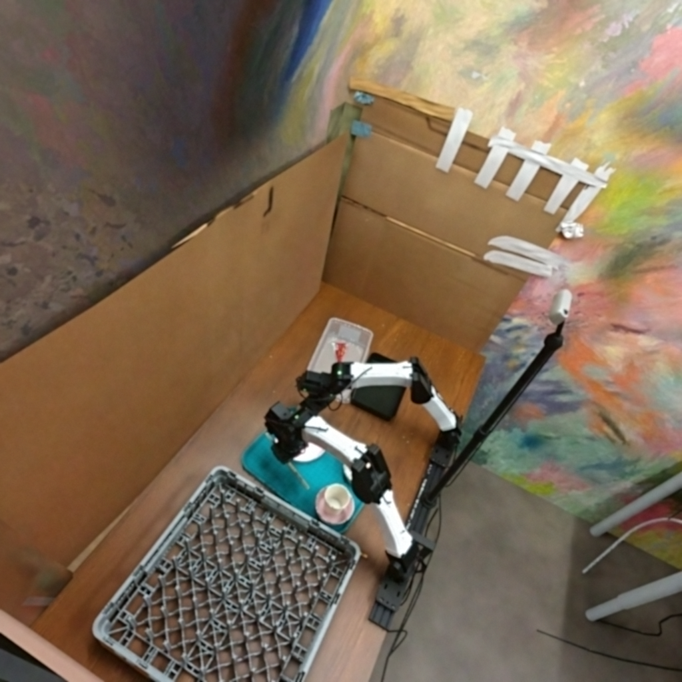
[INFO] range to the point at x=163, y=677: 1.03 m
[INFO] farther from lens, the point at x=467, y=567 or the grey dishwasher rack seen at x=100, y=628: The point at x=467, y=567
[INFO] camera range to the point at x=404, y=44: 1.43 m
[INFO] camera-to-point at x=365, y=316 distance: 2.08 m
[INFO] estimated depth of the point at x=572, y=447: 2.17 m
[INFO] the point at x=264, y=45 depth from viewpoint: 1.05 m
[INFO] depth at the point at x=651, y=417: 1.88 m
